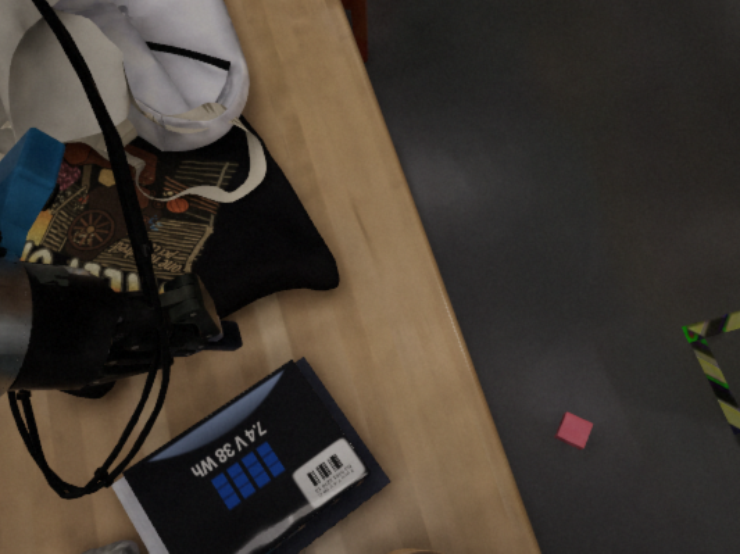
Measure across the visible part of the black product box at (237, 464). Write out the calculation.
Real span ≈ 12.9 cm
Edges: (206, 416), (287, 538)
Apparent span = sqrt((287 - 206)^2 + (538 - 416)^2) = 146 px
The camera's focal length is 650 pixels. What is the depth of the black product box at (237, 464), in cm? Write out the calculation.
Distance from the camera = focal length * real span / apparent span = 650 * 12.9 / 146 = 57.4 cm
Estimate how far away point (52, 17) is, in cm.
34.1
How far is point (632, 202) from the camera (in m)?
1.97
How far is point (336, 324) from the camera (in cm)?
69.1
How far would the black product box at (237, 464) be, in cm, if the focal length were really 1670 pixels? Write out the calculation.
Distance from the camera = focal length * real span / apparent span = 1670 * 12.9 / 146 = 147.6 cm
